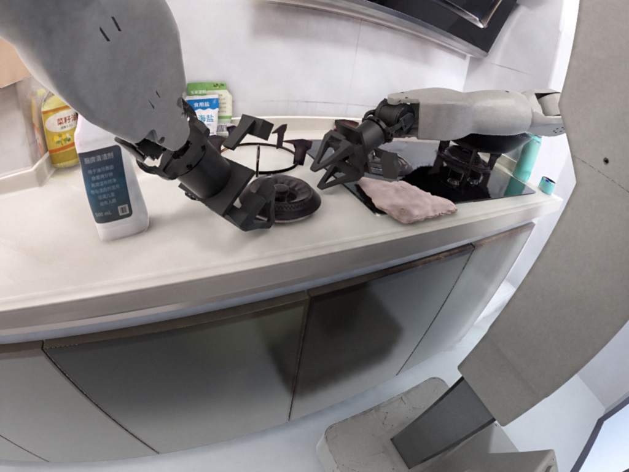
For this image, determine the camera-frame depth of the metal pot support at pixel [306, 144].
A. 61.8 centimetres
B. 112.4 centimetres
A
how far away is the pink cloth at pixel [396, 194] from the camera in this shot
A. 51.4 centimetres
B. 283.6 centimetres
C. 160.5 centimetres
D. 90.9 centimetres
A
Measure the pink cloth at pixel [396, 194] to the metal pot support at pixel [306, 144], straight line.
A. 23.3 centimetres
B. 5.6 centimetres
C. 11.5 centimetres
A
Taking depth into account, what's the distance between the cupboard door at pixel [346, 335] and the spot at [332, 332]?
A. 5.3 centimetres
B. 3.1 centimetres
A
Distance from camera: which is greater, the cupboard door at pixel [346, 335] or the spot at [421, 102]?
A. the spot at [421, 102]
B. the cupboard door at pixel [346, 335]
B
